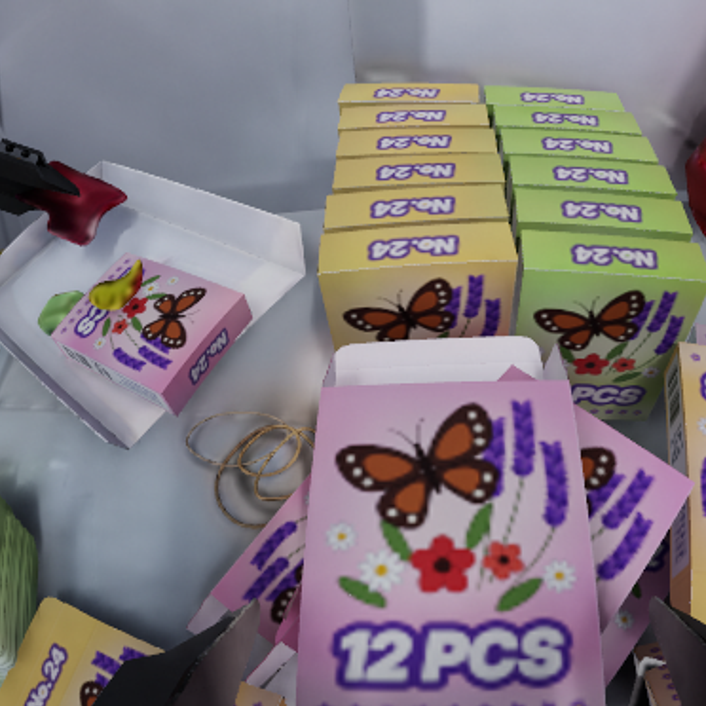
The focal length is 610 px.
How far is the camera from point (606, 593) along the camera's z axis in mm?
133

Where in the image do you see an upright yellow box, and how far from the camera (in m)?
(382,118), 0.256 m

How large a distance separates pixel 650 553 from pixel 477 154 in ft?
0.54

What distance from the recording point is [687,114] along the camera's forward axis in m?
0.30

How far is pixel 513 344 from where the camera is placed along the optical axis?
184 millimetres

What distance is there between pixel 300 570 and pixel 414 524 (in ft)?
0.29

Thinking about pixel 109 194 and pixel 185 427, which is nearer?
pixel 185 427

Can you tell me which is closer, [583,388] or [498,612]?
[498,612]

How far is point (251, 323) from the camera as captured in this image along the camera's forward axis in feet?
1.01

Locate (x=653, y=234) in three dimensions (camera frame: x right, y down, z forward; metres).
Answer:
(0.105, -0.045, 0.196)

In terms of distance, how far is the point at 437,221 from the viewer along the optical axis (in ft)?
0.68

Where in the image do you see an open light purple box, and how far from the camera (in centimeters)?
[490,534], 12.8 centimeters

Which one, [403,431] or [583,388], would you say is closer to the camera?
[403,431]

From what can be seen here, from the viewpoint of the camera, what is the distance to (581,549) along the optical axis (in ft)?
0.40

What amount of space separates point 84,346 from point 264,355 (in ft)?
0.31

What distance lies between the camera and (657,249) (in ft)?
0.62

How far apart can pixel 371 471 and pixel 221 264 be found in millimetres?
228

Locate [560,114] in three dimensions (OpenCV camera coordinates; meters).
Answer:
(0.089, -0.109, 0.247)

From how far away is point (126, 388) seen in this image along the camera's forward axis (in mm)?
290
